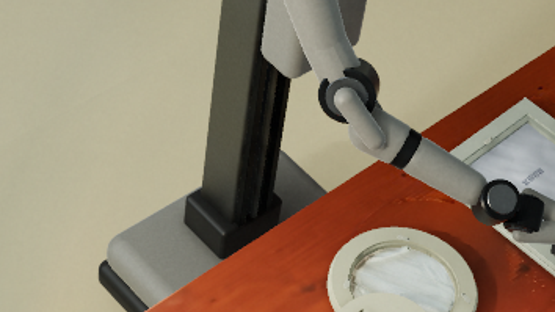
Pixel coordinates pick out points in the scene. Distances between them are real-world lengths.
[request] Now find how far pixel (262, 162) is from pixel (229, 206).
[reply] 0.13 m
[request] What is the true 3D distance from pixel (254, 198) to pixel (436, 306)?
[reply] 0.72 m
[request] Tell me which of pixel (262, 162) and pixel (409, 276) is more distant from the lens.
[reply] pixel (262, 162)
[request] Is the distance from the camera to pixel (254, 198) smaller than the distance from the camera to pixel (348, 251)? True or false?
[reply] false
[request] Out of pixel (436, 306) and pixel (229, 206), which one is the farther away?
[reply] pixel (229, 206)
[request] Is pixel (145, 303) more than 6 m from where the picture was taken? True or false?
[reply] false
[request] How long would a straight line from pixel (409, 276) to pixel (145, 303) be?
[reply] 0.83 m
